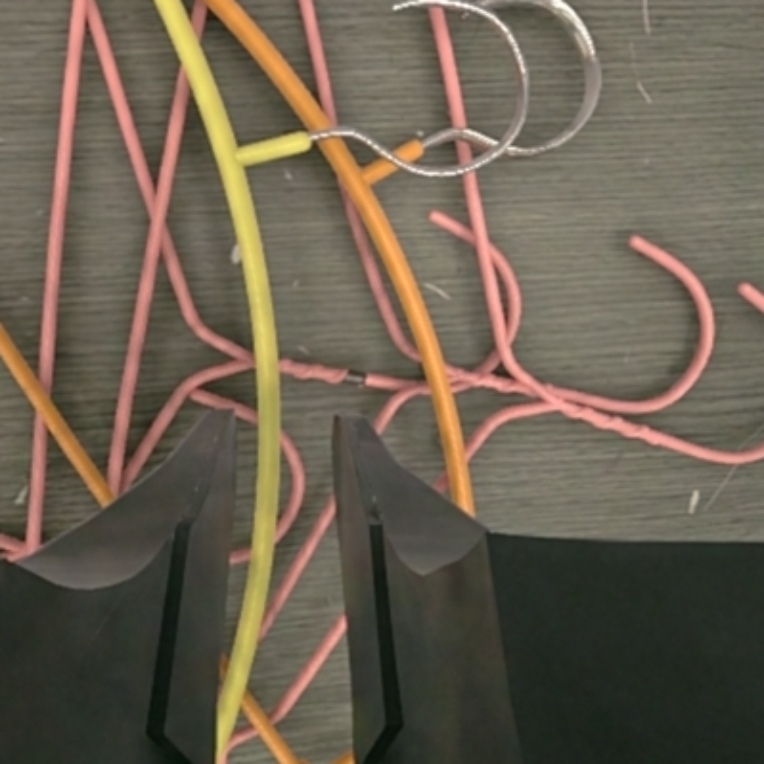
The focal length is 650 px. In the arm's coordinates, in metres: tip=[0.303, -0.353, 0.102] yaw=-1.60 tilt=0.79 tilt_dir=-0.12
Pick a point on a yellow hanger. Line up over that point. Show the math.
Yellow hanger: pixel (205, 96)
Where the gripper would land: (276, 375)
Error right in the image ≈ -0.016 m
Error up in the image ≈ 0.075 m
Image right, in the arm's axes = (cos(yaw), sin(yaw)) = (cos(-1.60), sin(-1.60)) = (-0.029, -1.000)
Image up, in the arm's axes = (-sin(yaw), cos(yaw)) = (1.000, -0.029)
Move = error right × image right + error up × image up = -0.016 × (-0.029, -1.000) + 0.075 × (1.000, -0.029) = (0.075, 0.014) m
Goal = tip + move = (0.303, -0.353) + (0.075, 0.014) = (0.378, -0.339) m
Distance to move = √(0.075² + 0.014²) = 0.076 m
Lined up to begin with (within 0.02 m)? 0.076 ≥ 0.02, so no
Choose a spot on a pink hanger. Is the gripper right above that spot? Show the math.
Pink hanger: pixel (483, 257)
Where the gripper would land: (276, 375)
Error right in the image ≈ 0.066 m
Error up in the image ≈ 0.033 m
Image right, in the arm's axes = (cos(yaw), sin(yaw)) = (cos(-1.60), sin(-1.60)) = (-0.029, -1.000)
Image up, in the arm's axes = (-sin(yaw), cos(yaw)) = (1.000, -0.029)
Move = error right × image right + error up × image up = 0.066 × (-0.029, -1.000) + 0.033 × (1.000, -0.029) = (0.031, -0.067) m
Goal = tip + move = (0.303, -0.353) + (0.031, -0.067) = (0.334, -0.420) m
Distance to move = √(0.031² + (-0.067)²) = 0.074 m
Lined up (within 0.02 m)? 0.074 ≥ 0.02, so no
